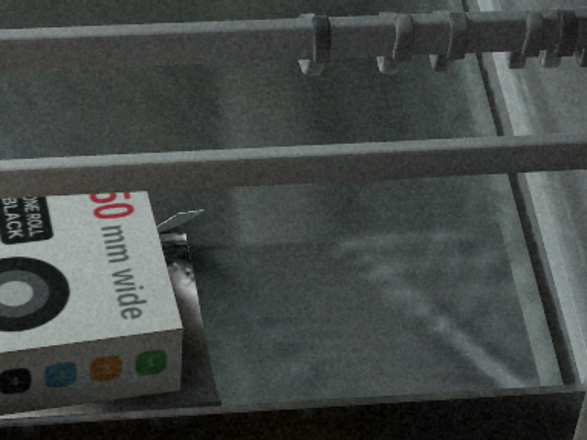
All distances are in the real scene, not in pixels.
The straight-line distance between the point at column 479, row 234 and the point at column 144, row 106 is 1 foot.
The point at column 479, row 234 is at a depth of 5 feet.
From the viewpoint of this photo, the point at column 242, row 323 is 5 feet away.
The point at column 210, row 327 appears at a camera distance of 5 feet.
